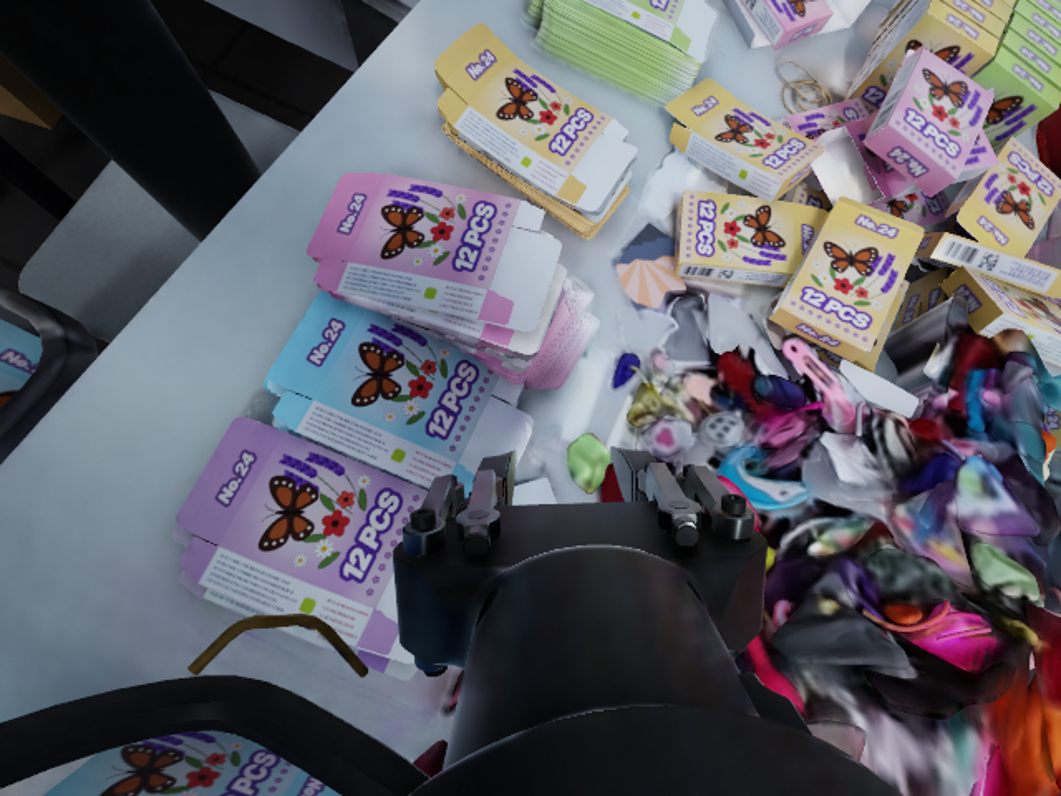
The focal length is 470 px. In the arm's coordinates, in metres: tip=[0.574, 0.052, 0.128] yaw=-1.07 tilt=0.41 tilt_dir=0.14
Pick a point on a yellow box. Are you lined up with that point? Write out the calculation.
Yellow box: at (1025, 274)
Where the gripper would land: (538, 467)
Error right in the picture: about 0.366 m
Error up in the picture: about 0.130 m
Picture right, in the arm's axes = (cos(yaw), sin(yaw)) = (cos(-1.07), sin(-1.07)) = (0.480, -0.877)
Picture up, in the arm's axes = (-sin(yaw), cos(yaw)) = (0.877, 0.480)
Move = error right * picture right + error up * picture up = 0.366 * (0.480, -0.877) + 0.130 * (0.877, 0.480) = (0.290, -0.259) m
New position = tip + move = (0.574, 0.052) + (0.290, -0.259) = (0.864, -0.207) m
Length of the move = sqrt(0.290^2 + (-0.259)^2) = 0.389 m
Lined up (within 0.02 m)? 0.389 >= 0.02, so no
